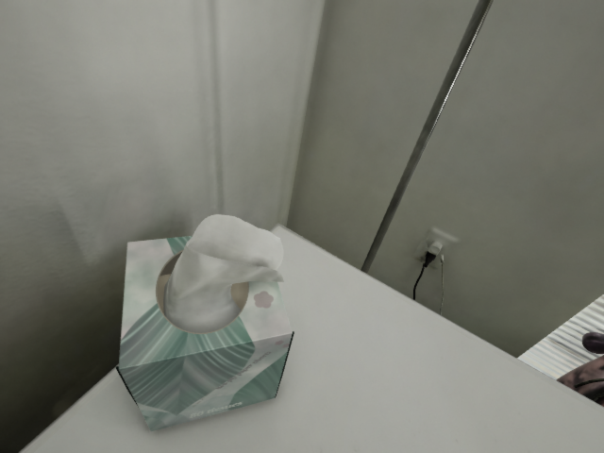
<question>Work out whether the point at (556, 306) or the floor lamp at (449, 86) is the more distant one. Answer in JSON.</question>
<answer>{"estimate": "point at (556, 306)"}</answer>
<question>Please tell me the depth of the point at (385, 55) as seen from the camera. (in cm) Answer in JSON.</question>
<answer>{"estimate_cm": 66.9}</answer>
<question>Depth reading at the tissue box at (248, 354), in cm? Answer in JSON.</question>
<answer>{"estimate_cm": 24.1}</answer>
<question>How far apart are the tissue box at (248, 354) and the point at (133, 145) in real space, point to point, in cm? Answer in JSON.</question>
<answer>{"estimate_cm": 35.8}</answer>
